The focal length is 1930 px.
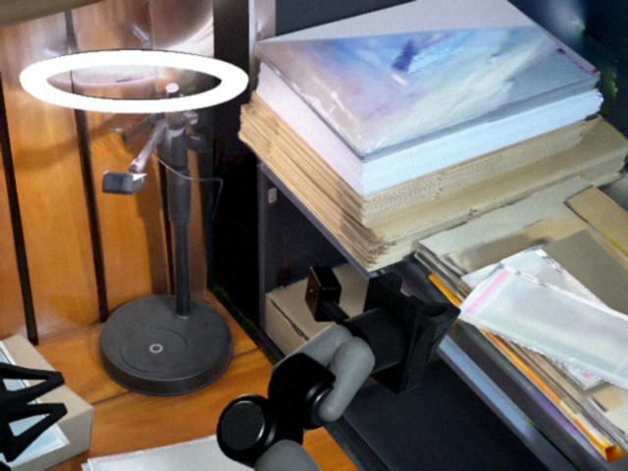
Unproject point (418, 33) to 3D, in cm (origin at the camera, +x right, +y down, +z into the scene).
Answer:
(11.7, -22.6, 216.7)

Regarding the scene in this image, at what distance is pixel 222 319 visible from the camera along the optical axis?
2.418 metres

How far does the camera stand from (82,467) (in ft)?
7.169

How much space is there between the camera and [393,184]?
2064mm

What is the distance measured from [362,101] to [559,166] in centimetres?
25.6

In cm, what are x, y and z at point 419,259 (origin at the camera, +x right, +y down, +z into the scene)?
(11.3, 2.6, 206.5)

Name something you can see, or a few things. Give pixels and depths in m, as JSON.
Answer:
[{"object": "packet", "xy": [566, 318], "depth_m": 1.933}, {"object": "black lamp stand", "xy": [143, 334], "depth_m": 2.393}, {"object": "cabinet", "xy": [519, 417], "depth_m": 1.944}]

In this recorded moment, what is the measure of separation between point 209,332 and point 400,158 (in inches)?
18.18

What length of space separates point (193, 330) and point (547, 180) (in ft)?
1.677

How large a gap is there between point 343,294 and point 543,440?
56.0 cm

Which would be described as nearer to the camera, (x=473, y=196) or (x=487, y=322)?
(x=487, y=322)

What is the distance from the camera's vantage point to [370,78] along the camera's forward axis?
82.14 inches

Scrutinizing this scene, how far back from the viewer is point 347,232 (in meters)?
2.091

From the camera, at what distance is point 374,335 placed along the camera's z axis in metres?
1.805

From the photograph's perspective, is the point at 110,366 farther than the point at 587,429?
Yes

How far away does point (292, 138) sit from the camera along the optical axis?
2.143 metres

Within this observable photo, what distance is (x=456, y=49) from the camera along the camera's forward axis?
2.145 meters

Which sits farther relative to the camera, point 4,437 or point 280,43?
point 280,43
